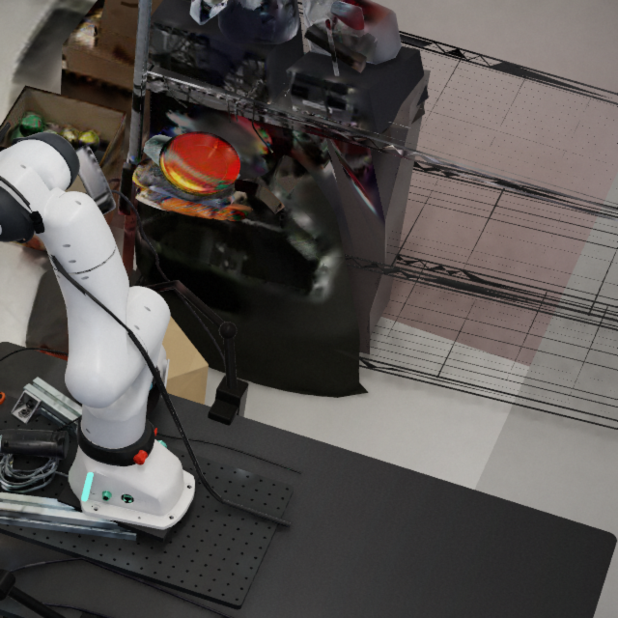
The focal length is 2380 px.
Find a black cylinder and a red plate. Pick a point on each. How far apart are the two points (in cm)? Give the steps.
Black cylinder: at (48, 441), depth ≈ 425.8 cm
Red plate: at (199, 166), depth ≈ 508.4 cm
Difference across the image ≈ 59.0 cm
Depth difference = 508.4 - 425.8 = 82.6 cm
Distance = √(difference across the image² + depth difference²) = √(59.0² + 82.6²) = 101.5 cm
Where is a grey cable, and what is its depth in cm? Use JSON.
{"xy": [40, 476], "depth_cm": 422.9}
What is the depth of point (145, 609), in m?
4.094
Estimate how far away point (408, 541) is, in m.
4.270
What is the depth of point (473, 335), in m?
5.692
